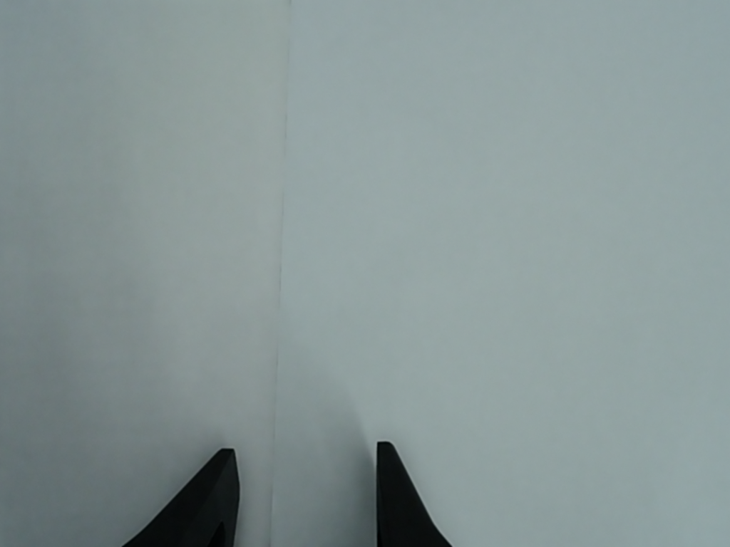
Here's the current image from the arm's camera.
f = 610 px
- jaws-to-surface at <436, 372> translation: Right 3 cm, then up 1 cm, then forward 2 cm.
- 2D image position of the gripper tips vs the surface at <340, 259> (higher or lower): Lower.
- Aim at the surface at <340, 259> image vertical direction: Up.
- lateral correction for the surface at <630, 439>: Right.
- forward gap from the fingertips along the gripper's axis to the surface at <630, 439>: 1 cm.
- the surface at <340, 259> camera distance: 16 cm.
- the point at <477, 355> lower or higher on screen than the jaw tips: Higher.
